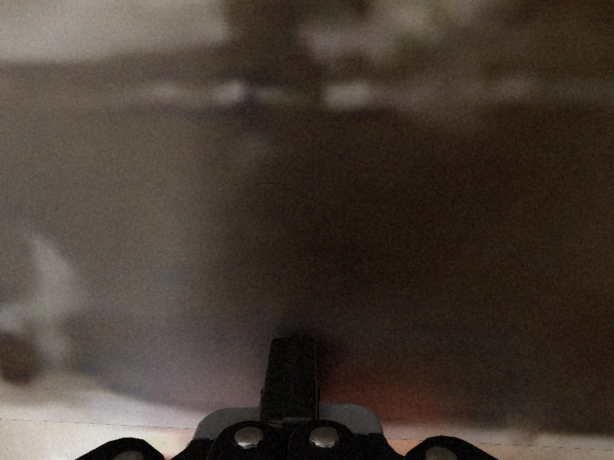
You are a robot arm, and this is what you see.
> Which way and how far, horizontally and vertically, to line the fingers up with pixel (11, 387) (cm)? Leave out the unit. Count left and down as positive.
+8.1, +1.0
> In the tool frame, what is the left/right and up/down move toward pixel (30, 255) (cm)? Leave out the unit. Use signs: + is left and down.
+6.9, -3.0
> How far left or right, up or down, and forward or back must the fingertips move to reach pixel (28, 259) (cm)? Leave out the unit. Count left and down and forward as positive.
+7.0, -2.8, +0.6
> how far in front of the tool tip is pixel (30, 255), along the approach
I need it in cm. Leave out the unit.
0.6
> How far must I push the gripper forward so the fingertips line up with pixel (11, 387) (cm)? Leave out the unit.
0.7
